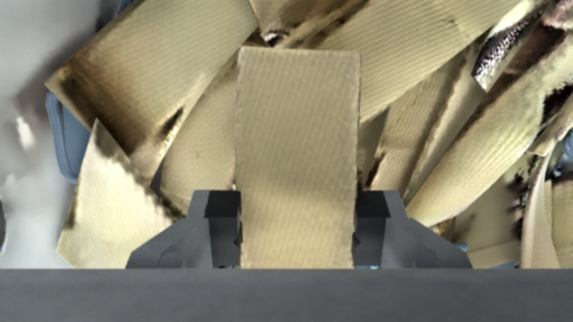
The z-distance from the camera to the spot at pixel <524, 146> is 203 mm.
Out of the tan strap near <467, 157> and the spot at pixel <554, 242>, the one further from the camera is the spot at pixel <554, 242>.
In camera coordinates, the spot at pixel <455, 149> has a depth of 205 mm.
